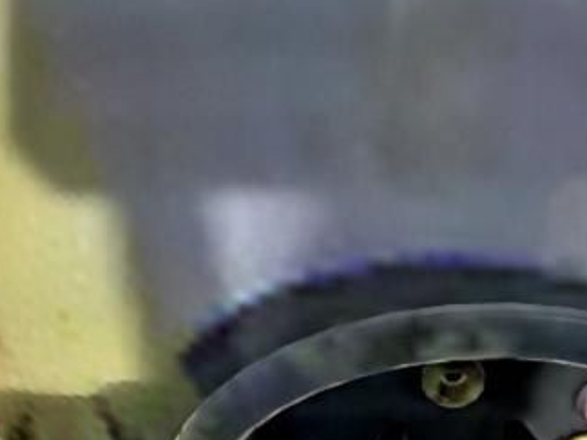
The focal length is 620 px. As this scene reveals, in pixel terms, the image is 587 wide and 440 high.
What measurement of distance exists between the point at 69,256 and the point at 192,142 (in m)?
0.027

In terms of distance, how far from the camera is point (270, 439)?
0.120 m

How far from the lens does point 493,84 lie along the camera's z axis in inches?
2.61

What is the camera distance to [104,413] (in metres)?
0.098

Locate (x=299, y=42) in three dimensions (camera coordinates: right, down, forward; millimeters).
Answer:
(0, -20, 70)

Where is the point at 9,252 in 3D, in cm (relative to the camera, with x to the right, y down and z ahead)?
(-4.4, 0.4, 9.0)

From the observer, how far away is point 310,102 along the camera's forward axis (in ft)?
0.236

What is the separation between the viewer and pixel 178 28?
0.072 metres

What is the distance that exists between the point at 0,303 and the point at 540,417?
0.098m

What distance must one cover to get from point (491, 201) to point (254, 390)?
0.041 metres

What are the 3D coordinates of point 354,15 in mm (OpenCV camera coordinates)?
(6, -23, 67)

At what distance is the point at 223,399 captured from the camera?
0.087 meters

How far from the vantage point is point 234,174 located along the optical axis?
0.254ft

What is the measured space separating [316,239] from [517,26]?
0.035 meters

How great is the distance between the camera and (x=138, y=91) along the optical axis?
0.076 metres

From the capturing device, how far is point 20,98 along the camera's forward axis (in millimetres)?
80
